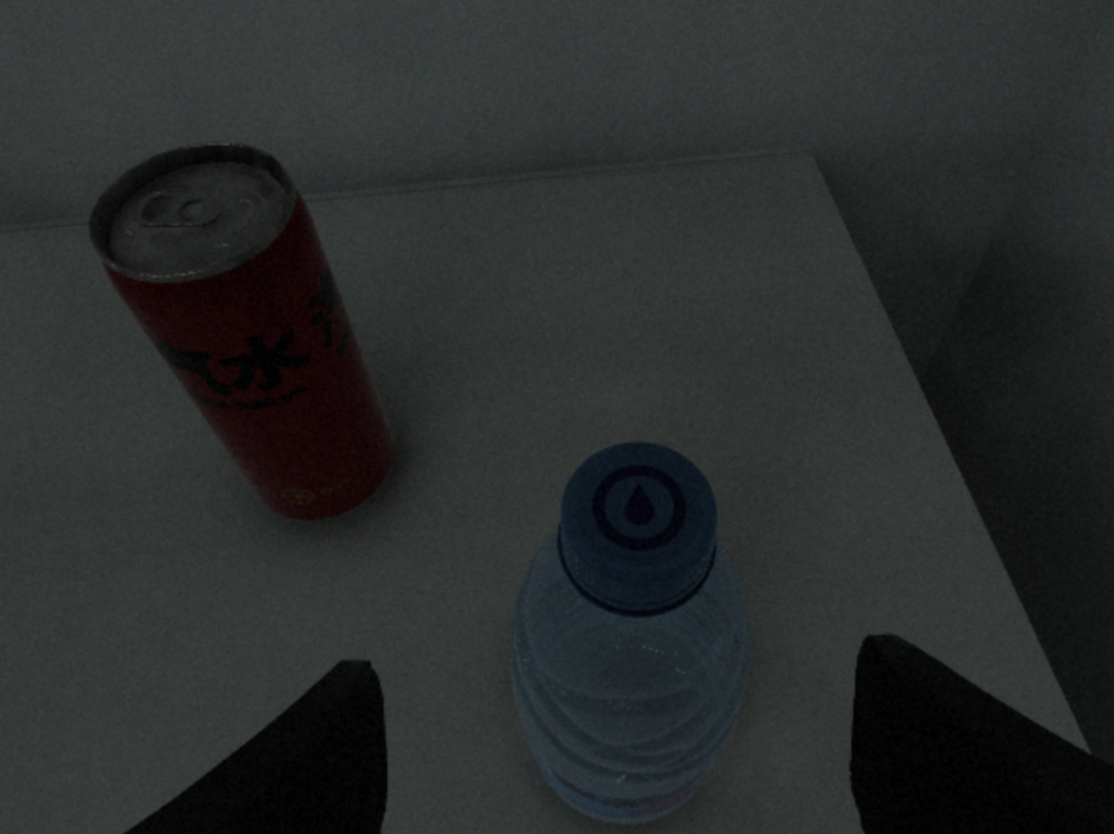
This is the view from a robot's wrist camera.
- What's the grasp width for the red soda can located at (269,360)?
- 54 mm
- Give me the longest visible dimension of the red soda can located at (269,360).
- 145 mm
- Please tell me whether the red soda can located at (269,360) or the clear water bottle located at (615,708) is farther from the camera.
- the red soda can
